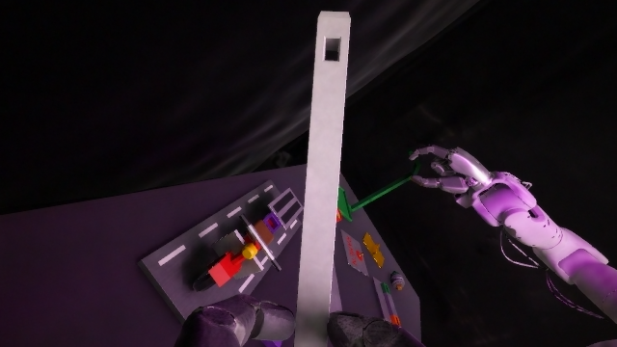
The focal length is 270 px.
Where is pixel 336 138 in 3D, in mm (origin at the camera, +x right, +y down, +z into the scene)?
(14, -17, 127)

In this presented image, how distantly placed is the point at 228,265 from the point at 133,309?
0.09 metres

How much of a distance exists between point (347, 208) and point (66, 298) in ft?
2.32

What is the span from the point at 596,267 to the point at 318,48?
36.09 inches

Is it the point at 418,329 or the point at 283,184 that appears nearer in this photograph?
the point at 283,184

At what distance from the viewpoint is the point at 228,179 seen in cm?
44.6

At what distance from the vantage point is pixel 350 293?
573 mm

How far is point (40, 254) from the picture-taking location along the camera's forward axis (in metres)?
0.21

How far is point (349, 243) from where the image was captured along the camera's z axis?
707 mm

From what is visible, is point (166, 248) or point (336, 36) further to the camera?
point (166, 248)

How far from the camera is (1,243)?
0.20 metres

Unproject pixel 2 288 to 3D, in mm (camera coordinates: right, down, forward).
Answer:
(-212, 80, 184)

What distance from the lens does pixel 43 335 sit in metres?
0.19

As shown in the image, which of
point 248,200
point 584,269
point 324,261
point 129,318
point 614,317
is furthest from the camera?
point 584,269

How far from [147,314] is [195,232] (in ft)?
0.32

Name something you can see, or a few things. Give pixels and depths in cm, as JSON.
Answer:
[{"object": "white ramen panel", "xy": [353, 249], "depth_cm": 70.7}, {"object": "green tray", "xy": [342, 205], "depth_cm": 82.4}, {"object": "yellow panel", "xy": [374, 251], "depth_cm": 80.6}, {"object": "rectangular panel", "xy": [391, 310], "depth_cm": 65.4}]

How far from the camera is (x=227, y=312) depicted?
0.10 metres

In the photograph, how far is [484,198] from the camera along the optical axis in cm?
63.7
